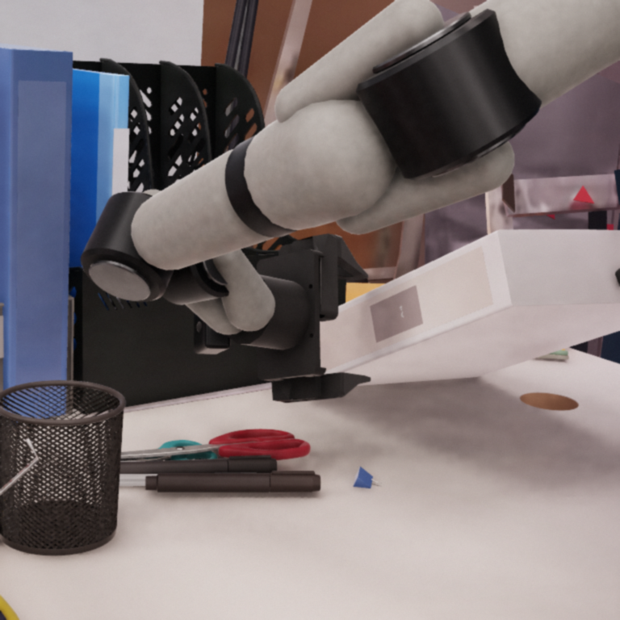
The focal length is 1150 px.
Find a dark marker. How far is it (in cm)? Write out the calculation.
Location: (173, 482)
Edge pixels: (145, 483), (269, 483)
Span in pixels = 269 - 145 = 124 px
True span: about 9.6 cm
Depth = focal length * true span / span in pixels = 1150 * 9.6 / 124 = 89.0 cm
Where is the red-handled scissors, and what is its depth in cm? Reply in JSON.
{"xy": [256, 439], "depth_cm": 99.5}
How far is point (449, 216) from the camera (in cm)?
269.7
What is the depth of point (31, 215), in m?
0.98
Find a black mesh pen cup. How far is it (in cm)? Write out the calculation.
Location: (39, 529)
Edge pixels: (62, 380), (62, 555)
Span in pixels = 555 - 380 = 175 px
True span: about 12.9 cm
Depth = focal length * true span / span in pixels = 1150 * 12.9 / 175 = 84.8 cm
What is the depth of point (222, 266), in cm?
84.6
